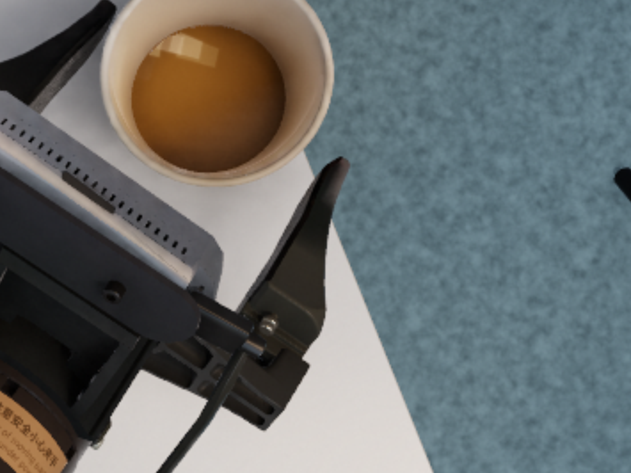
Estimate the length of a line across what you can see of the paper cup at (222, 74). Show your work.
Actual span ~ 7.5 cm
Edges: (99, 74), (334, 74)
Span in the image = 334 - 99 = 235 px
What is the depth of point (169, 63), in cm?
72.1
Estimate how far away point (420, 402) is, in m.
1.479
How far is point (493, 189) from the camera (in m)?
1.507
